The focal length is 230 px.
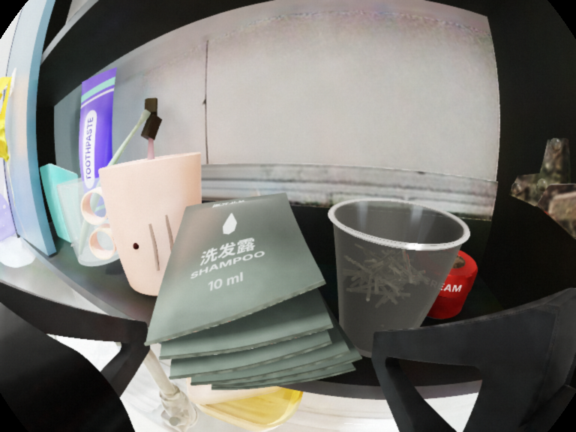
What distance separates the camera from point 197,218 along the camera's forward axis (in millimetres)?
125

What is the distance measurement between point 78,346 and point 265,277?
29.8 cm

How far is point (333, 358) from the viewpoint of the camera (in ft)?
0.258

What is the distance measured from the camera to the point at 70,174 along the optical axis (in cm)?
21.8

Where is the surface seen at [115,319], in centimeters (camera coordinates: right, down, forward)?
(-6.4, 3.9, 6.4)

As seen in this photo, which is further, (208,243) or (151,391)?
(151,391)

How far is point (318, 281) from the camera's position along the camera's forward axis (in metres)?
0.066

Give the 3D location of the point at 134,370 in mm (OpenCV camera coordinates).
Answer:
(-64, 64, 67)

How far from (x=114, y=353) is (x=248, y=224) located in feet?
0.877

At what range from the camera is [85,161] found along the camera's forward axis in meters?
0.178

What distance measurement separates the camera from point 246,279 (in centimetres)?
7.6

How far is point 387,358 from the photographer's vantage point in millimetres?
69

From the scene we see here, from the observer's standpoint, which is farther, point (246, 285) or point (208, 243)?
point (208, 243)

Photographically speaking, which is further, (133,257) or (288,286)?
(133,257)

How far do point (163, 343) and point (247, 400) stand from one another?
20.9cm

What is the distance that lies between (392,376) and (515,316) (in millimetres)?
56

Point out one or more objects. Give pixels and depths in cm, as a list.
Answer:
- pink cup [142,249]: 13.3 cm
- purple toothpaste tube [90,163]: 17.9 cm
- blue grey cabinet door [24,214]: 18.4 cm
- steel tap [177,418]: 21.7 cm
- stacked shampoo packets [217,278]: 7.9 cm

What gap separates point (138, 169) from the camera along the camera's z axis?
116mm
